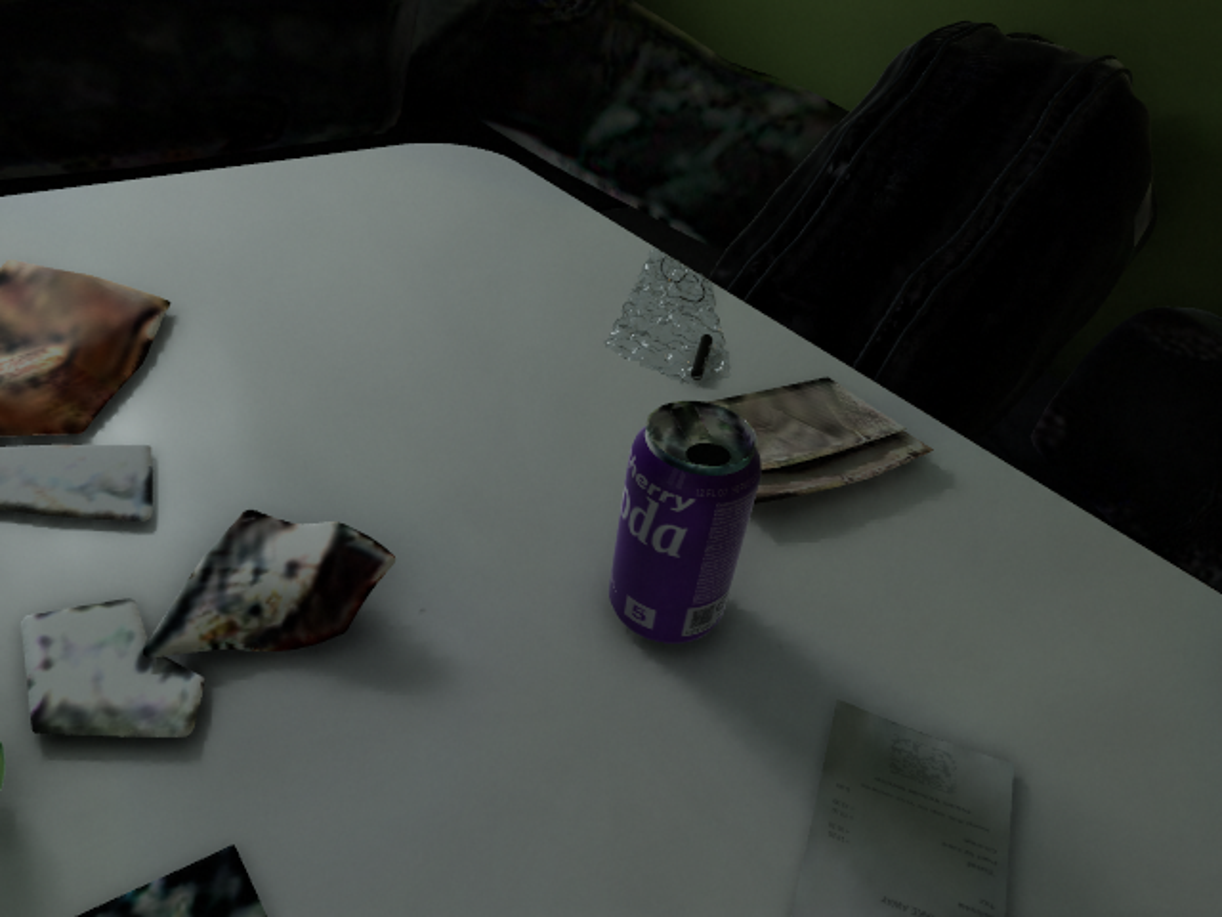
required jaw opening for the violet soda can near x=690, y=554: 63 millimeters.
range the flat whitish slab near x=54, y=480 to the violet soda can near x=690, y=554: 379 millimeters.
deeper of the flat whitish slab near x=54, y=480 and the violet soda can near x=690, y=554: The flat whitish slab.
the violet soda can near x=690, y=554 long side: 129 millimeters.
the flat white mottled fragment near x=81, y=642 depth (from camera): 428 millimeters.
